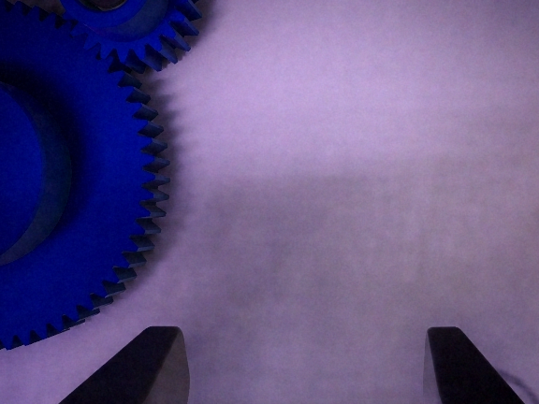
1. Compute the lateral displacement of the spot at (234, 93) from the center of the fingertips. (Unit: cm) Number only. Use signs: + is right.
-1.7
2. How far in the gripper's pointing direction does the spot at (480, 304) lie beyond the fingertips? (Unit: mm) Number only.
36
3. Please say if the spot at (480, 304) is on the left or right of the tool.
right
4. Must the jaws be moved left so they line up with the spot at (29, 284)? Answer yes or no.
yes
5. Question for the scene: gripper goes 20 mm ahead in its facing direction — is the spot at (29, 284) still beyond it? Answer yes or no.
yes
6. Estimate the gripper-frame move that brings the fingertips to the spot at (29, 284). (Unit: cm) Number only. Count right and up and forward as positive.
[-5.1, -1.1, 3.1]
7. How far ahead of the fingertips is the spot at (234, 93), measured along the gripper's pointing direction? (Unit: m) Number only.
0.057
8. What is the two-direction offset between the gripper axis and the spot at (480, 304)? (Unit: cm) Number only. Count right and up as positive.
[3.0, -1.9]
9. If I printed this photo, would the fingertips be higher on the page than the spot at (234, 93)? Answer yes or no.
no
